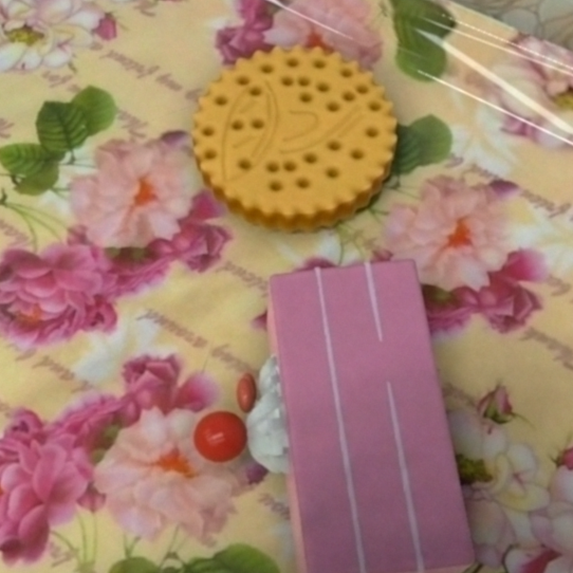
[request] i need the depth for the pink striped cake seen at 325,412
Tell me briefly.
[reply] 0.186m from the camera.
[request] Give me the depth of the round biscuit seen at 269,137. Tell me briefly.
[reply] 0.237m, roughly.
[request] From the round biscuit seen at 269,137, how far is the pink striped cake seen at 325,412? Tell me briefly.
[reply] Somewhere around 0.082m.
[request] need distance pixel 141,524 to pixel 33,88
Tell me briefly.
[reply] Just about 0.126m.
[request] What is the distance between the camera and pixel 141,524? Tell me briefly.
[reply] I'd say 0.204m.
